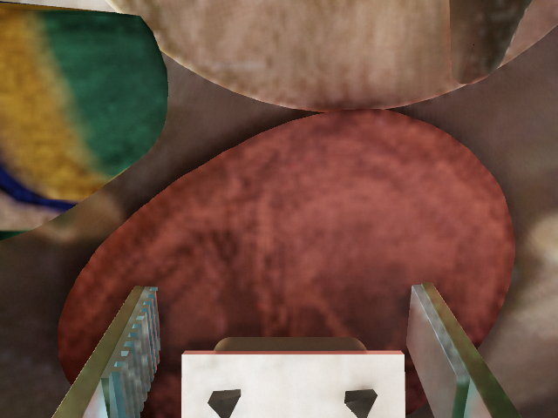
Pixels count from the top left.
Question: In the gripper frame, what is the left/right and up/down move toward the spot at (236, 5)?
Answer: left 13 millimeters and up 95 millimeters

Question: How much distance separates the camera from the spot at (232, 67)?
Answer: about 152 millimeters

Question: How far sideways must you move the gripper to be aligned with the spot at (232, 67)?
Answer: left 16 millimeters

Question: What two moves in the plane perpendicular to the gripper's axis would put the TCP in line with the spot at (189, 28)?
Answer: left 28 millimeters and up 89 millimeters

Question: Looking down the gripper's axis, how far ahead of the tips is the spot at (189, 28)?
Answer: about 13 millimeters

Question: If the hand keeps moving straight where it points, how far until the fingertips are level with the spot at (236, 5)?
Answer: about 7 millimeters

